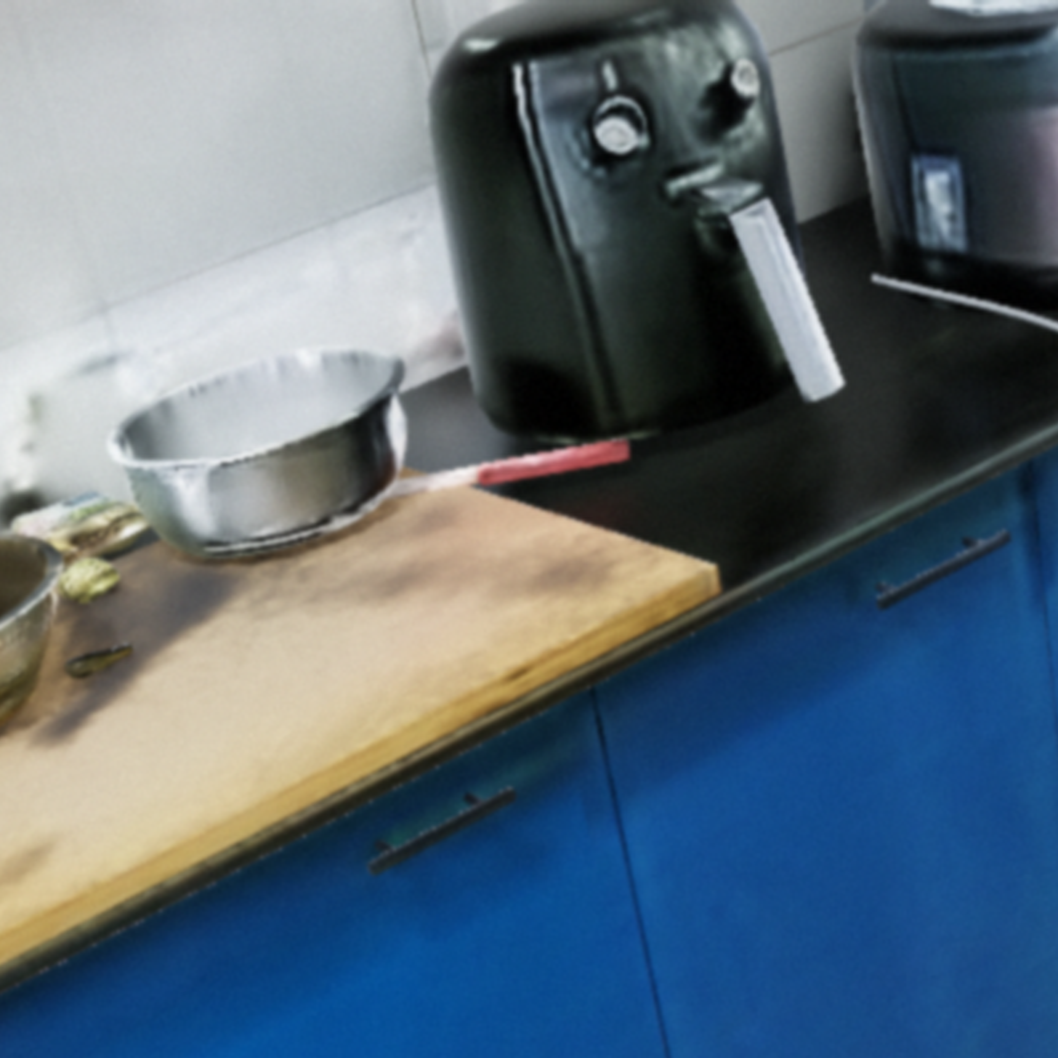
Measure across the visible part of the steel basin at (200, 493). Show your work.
True size: about 19.7 cm
Edge pixels: (133, 499), (406, 408)
Size in pixels = sqrt((406 - 133)^2 + (499 - 408)^2) = 288 px
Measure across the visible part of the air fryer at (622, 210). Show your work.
True size: about 24.8 cm
Edge pixels: (446, 249), (789, 175)
Size in pixels = sqrt((789 - 446)^2 + (249 - 175)^2) = 351 px
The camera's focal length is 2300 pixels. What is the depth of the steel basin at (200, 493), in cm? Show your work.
Depth = focal length * true size / size in pixels = 2300 * 19.7 / 288 = 157.3 cm
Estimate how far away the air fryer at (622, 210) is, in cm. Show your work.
Depth = focal length * true size / size in pixels = 2300 * 24.8 / 351 = 162.5 cm
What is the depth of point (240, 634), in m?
1.469
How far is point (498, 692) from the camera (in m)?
1.337
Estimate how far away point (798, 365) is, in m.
1.553
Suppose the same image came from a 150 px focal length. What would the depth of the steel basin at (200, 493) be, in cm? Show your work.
Depth = focal length * true size / size in pixels = 150 * 19.7 / 288 = 10.3 cm
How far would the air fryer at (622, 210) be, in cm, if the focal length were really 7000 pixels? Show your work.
Depth = focal length * true size / size in pixels = 7000 * 24.8 / 351 = 494.6 cm
